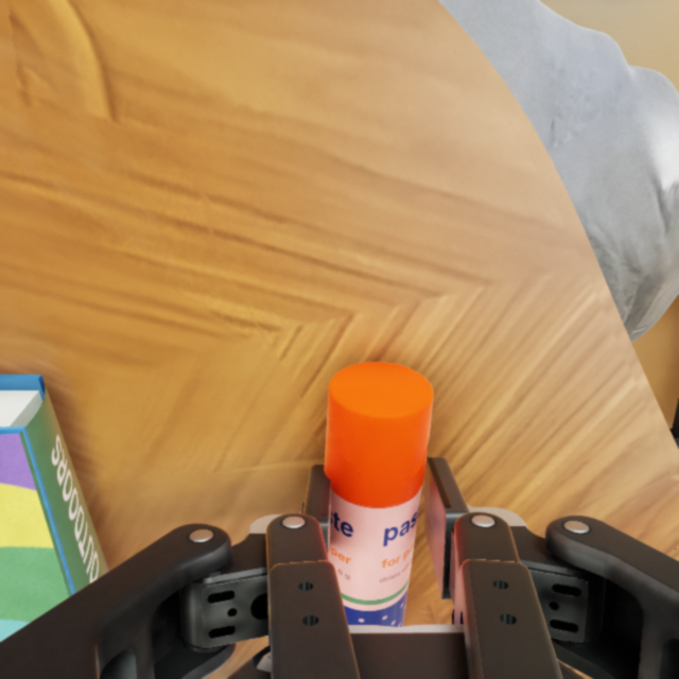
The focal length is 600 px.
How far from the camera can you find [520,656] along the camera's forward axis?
8.2cm

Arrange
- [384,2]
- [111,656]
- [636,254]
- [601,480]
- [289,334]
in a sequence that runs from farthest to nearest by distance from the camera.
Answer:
[636,254], [601,480], [289,334], [384,2], [111,656]

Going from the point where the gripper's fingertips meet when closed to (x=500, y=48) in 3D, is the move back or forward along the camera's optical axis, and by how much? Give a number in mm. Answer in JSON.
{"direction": "forward", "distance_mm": 386}

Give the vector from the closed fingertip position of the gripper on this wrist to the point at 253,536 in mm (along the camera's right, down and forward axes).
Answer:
(-29, 1, -40)

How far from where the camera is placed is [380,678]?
3.47 inches

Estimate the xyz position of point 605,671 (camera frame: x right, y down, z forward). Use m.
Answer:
(0.051, 0.064, 0.116)

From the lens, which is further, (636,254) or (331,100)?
(636,254)

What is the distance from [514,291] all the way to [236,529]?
11.6 cm

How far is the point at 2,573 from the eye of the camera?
15.9cm

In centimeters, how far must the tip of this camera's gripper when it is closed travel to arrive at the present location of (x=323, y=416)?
2.6

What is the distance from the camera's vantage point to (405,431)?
0.147m

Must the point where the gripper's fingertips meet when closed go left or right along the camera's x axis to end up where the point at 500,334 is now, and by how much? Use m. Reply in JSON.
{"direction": "right", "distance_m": 0.035}

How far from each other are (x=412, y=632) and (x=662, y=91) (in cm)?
68.6

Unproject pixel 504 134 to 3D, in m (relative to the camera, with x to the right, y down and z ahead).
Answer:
(0.039, -0.048, 0.142)

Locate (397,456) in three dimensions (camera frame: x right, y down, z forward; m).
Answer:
(0.014, 0.029, 0.149)

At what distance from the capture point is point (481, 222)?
0.151 metres

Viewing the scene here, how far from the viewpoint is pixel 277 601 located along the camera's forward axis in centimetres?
9.7

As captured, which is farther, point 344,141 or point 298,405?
point 298,405

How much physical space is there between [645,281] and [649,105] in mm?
183

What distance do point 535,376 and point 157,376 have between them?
107 millimetres

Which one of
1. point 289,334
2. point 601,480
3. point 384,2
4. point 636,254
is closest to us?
point 384,2

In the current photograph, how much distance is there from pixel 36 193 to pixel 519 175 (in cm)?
11.8

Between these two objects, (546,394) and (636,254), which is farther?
(636,254)

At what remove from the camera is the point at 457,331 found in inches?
6.50

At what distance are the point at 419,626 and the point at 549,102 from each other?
0.586m

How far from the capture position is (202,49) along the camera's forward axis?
13.3cm

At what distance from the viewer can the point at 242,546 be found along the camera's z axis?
0.132 meters
